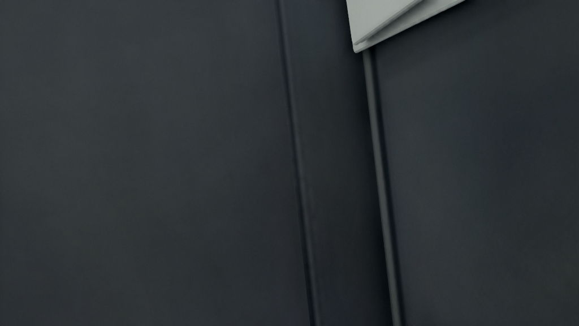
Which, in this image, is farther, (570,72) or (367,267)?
(367,267)

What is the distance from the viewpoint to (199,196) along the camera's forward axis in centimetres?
34.5

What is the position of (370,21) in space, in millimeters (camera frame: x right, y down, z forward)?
(45, -78, 321)

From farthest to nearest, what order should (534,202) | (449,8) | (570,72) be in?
(449,8), (534,202), (570,72)

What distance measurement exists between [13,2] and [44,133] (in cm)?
7.3

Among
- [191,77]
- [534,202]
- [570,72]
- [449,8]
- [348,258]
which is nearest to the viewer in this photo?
[570,72]

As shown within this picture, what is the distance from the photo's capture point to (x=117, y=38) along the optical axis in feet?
1.097

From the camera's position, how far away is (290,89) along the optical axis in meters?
0.365

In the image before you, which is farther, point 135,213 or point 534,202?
point 135,213

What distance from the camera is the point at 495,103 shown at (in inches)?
10.18

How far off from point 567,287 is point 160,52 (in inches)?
9.63

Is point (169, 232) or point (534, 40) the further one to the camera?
point (169, 232)

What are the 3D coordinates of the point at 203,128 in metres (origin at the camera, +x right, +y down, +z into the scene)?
(-0.051, -0.021, 0.347)

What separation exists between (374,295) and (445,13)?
0.184 metres

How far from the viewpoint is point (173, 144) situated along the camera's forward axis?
0.342 metres

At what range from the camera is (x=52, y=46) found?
32.4 cm

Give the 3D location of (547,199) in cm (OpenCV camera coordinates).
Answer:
(10.4, 1.5, 23.5)

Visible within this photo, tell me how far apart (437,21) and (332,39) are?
0.308 feet

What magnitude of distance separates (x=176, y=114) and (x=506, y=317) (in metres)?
0.208

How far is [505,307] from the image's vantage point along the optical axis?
267mm

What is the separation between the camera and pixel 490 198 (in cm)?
26.9

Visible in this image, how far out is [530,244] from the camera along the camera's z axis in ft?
0.810

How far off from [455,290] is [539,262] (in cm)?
7.0
